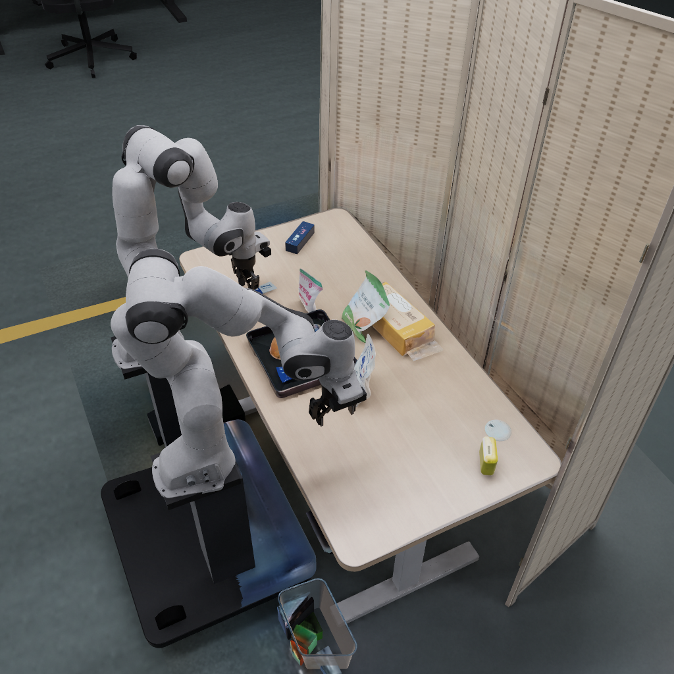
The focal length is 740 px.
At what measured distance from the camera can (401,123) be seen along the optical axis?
2586 mm

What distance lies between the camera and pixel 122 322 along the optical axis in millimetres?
1557

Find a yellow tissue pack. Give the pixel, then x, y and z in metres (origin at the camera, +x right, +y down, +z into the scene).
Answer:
(413, 332), at (0.240, -0.013, 2.314)

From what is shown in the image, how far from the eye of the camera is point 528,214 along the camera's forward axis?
2.204 meters

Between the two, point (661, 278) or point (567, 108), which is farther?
point (567, 108)

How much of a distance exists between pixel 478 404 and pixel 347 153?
3.607 ft

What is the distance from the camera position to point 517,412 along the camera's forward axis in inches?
86.35

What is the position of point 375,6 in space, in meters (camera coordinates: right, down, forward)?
(0.122, -1.046, 2.334)

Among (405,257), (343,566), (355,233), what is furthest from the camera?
(405,257)

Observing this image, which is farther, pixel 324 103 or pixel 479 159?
pixel 324 103

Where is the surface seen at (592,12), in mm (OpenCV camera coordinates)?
(607, -774, 1758)

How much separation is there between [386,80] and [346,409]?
113.1cm

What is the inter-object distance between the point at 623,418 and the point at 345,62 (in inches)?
57.44

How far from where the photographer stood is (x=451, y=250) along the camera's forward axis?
282.0cm

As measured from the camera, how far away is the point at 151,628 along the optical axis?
2.394 m

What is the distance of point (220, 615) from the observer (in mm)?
2428

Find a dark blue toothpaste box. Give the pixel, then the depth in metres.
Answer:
(307, 232), 2.721 metres

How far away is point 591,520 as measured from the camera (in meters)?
2.682

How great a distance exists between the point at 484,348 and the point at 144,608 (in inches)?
57.74
